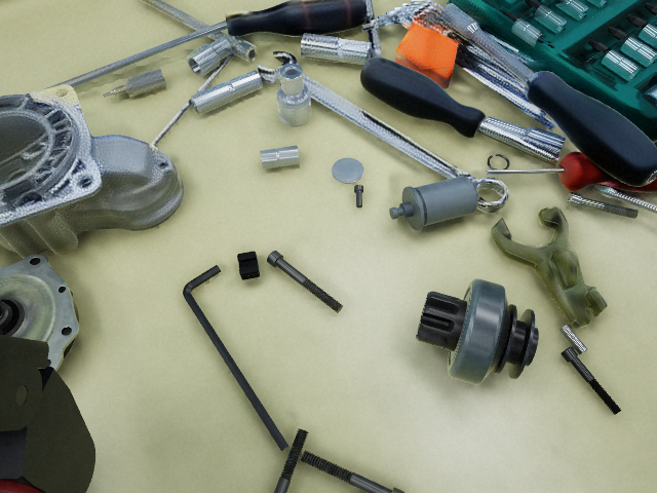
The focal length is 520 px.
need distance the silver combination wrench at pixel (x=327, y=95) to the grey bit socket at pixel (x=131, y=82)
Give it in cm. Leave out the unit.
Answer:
13.8
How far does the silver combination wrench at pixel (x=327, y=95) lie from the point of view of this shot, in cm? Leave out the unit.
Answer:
36.2
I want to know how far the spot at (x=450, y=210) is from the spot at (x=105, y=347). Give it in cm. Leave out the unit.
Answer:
20.4
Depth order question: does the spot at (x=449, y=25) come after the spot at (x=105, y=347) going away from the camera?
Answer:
Yes.
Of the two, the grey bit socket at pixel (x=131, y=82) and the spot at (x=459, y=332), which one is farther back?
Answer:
grey bit socket at pixel (x=131, y=82)
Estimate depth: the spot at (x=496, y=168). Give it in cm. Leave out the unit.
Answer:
33.1
